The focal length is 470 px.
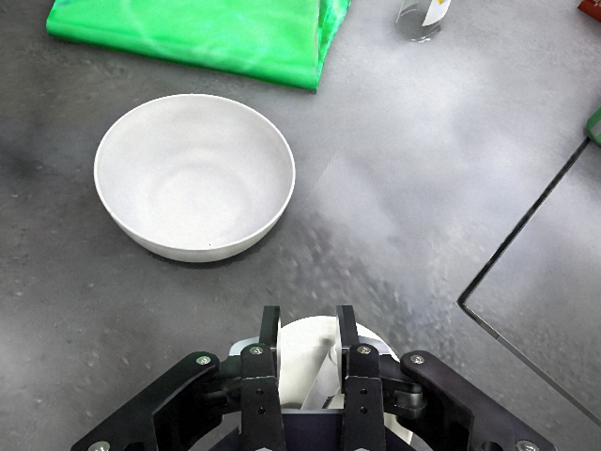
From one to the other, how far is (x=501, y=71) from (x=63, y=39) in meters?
0.577

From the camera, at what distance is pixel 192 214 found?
1.480 feet

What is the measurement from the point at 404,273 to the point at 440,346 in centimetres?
7.6

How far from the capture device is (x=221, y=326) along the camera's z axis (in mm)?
407

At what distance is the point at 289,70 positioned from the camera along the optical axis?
562 millimetres

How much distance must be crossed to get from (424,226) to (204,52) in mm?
327

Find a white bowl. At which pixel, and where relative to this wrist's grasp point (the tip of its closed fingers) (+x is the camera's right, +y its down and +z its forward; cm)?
[177,202], offset (-12.2, -6.9, 23.3)

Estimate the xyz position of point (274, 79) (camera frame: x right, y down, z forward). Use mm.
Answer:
(-31, -177, 569)

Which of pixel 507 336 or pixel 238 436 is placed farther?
pixel 507 336

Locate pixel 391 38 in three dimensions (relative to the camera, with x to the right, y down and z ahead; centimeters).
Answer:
(12.8, -26.5, 66.5)

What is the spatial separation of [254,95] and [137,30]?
0.156m

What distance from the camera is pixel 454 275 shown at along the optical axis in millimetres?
473

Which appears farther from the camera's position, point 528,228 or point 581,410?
point 528,228

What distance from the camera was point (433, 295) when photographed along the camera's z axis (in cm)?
45.7

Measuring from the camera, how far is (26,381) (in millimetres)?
360

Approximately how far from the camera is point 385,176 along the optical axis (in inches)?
20.77

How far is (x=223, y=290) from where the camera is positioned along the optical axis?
42.4 cm

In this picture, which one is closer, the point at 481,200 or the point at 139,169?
the point at 139,169
